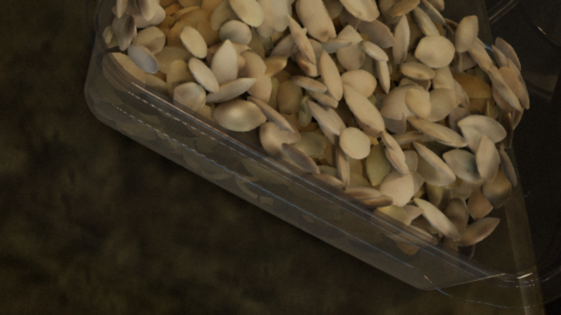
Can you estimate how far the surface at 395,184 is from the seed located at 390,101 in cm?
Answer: 3.3 cm
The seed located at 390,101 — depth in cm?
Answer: 60.0 cm
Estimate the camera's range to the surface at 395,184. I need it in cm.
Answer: 58.3 cm
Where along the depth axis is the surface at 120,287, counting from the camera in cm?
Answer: 57.8 cm
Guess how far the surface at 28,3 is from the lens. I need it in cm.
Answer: 60.0 cm
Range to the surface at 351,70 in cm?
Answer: 59.2 cm
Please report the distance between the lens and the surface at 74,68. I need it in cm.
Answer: 59.8 cm
